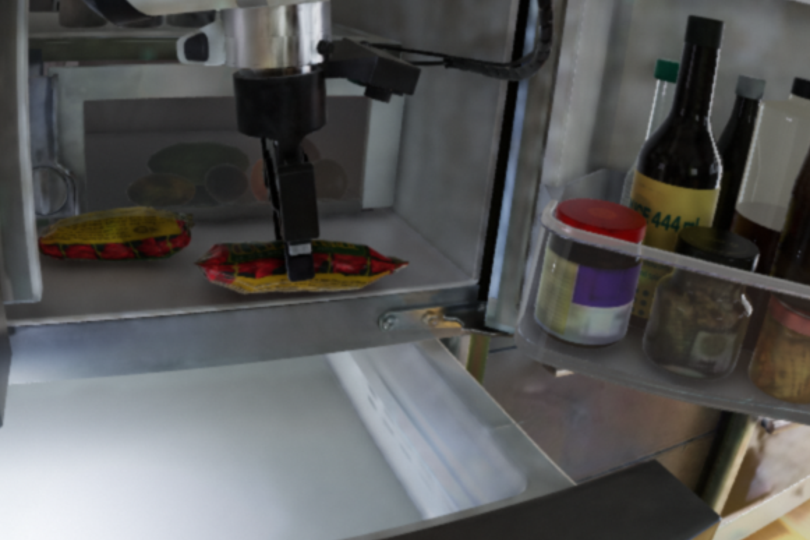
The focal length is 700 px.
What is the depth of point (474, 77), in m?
0.660
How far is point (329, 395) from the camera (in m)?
0.800
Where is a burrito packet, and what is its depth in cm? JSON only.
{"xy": [353, 271], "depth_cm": 58.5}
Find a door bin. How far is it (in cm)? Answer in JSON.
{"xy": [669, 330], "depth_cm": 43.3}
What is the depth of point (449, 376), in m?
0.657
